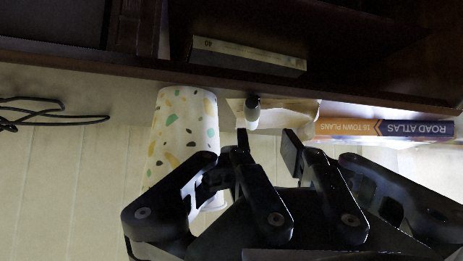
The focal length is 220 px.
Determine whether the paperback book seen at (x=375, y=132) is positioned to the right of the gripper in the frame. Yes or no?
Yes
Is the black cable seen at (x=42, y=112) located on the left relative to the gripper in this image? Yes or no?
Yes
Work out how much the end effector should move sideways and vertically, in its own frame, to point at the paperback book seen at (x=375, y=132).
0.179 m right / 0.045 m down
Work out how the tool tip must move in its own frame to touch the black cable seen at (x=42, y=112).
0.266 m left / 0.012 m down / 0.114 m forward
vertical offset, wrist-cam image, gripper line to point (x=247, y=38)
0.078 m up
